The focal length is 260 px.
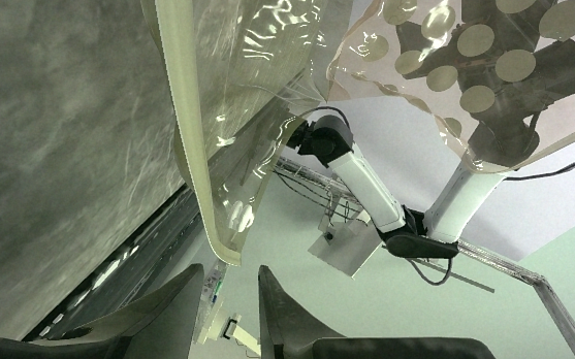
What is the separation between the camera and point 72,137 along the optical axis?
102 mm

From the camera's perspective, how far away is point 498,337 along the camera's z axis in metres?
1.297

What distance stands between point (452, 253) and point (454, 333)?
3.804 feet

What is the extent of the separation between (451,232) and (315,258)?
2.860ft

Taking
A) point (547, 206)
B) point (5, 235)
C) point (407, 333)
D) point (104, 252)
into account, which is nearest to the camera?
point (5, 235)

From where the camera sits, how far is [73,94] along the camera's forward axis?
94 millimetres

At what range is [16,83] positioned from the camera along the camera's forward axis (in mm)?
74

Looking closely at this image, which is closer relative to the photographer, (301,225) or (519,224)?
(519,224)

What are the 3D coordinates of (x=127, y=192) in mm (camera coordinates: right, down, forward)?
(-98, 8, 155)

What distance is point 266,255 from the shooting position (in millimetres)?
1413

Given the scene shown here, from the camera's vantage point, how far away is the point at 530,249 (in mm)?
885

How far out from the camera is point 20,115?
0.260 ft

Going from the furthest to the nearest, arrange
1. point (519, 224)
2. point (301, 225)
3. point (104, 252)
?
point (301, 225) > point (519, 224) > point (104, 252)

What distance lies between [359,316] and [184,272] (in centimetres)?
161.3

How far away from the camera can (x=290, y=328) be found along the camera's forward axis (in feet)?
0.224

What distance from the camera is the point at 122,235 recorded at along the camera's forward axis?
0.171 m

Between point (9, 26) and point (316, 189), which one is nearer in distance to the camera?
point (9, 26)

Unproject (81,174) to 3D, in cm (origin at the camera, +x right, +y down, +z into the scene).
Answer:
(-9.3, -0.2, 11.4)

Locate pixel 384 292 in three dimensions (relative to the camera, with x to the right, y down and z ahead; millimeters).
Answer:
(469, 552, 1329)

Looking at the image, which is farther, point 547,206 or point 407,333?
point 407,333

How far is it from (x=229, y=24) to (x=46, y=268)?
18.6 cm

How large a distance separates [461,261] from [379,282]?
36.2cm

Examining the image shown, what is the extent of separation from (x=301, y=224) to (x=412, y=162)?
0.564 metres
